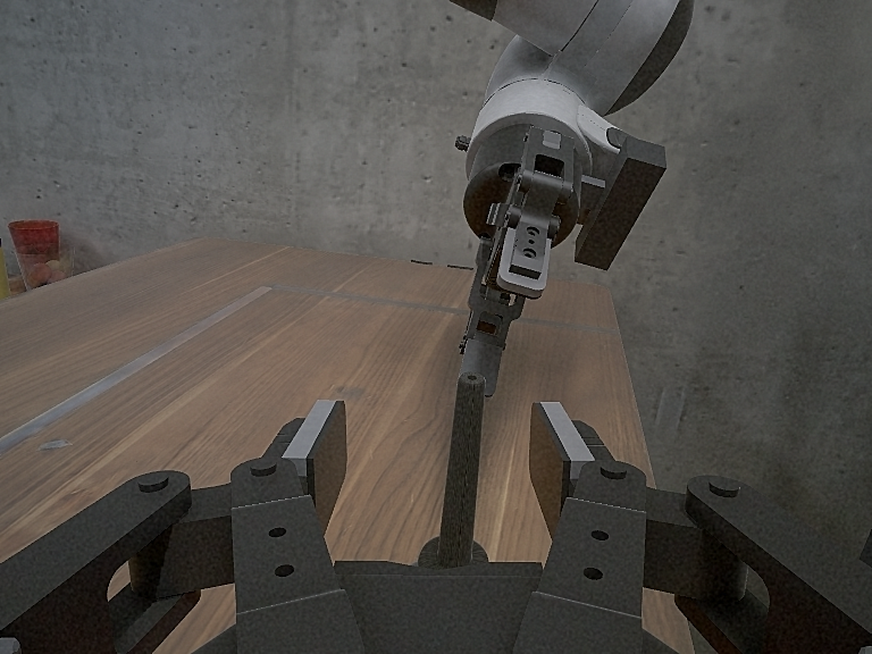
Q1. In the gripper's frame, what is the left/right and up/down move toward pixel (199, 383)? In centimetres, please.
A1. Move 22.1 centimetres to the left and 10.8 centimetres down.

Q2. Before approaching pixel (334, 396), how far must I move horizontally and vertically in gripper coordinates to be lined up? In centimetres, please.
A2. The in-plane displacement from the gripper axis to pixel (334, 396) amounts to 9.5 centimetres to the left and 11.9 centimetres down.

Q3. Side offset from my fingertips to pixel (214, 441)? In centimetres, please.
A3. My estimate is 17.4 centimetres to the left.

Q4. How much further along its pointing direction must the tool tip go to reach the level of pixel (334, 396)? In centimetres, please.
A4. 35.7 centimetres from the fingertips.

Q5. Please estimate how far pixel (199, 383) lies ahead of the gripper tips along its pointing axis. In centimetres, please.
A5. I'd say 36.5 centimetres.

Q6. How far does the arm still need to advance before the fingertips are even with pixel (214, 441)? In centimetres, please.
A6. Looks like 27.3 centimetres.

